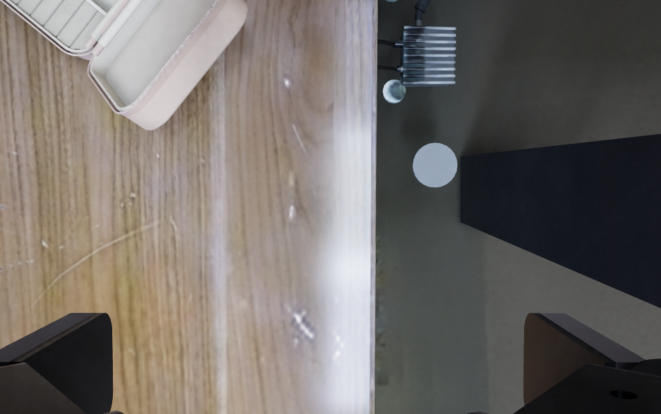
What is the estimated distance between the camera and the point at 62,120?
44.1cm

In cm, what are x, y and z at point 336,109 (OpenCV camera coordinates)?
(0.4, -7.0, 43.8)

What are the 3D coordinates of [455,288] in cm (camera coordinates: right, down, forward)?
(26.9, 17.5, 131.9)

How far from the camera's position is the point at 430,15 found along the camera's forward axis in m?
1.285

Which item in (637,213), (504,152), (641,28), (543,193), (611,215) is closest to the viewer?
(637,213)

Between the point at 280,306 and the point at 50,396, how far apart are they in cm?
39.2

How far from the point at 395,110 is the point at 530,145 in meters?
0.295

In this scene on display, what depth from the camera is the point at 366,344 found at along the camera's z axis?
17.62 inches

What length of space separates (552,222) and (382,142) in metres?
0.601

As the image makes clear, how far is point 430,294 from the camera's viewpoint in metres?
1.320

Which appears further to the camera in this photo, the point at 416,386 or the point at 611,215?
the point at 416,386

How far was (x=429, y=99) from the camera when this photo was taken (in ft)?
4.249

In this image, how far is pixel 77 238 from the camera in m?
0.446

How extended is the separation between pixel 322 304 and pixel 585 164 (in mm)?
355

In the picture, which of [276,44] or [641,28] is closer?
[276,44]

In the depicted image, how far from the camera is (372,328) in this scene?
44.7 cm

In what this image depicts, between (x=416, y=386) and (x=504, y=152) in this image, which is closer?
(x=504, y=152)

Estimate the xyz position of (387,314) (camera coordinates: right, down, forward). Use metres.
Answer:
(0.123, 0.230, 1.324)

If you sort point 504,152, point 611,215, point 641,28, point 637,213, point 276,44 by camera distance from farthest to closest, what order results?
point 641,28 > point 504,152 > point 611,215 > point 637,213 > point 276,44

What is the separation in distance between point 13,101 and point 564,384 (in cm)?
46.4

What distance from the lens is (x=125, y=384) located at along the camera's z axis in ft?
1.482

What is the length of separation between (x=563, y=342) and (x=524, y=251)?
49.82 inches

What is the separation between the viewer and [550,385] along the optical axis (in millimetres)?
112
